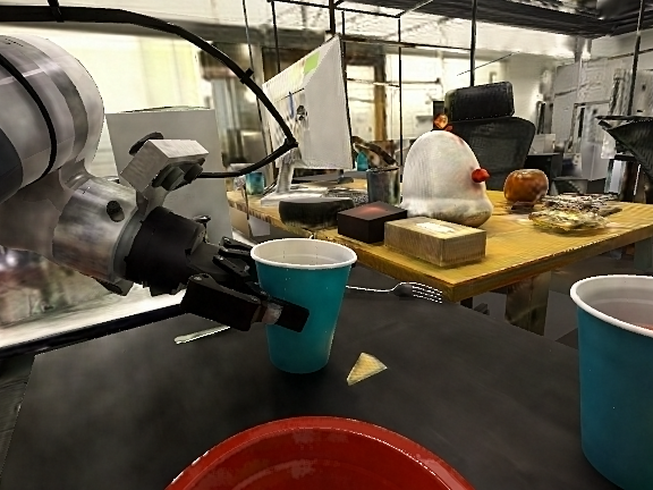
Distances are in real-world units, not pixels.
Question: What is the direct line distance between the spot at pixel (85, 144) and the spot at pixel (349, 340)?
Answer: About 32.4 cm.

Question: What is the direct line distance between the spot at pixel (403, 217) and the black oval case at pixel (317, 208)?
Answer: About 21.9 cm.

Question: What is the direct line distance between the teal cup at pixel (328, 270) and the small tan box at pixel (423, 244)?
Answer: About 32.2 cm.

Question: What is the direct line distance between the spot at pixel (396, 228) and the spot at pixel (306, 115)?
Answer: About 71.6 cm.

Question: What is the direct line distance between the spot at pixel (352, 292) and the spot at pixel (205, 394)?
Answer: About 26.2 cm.

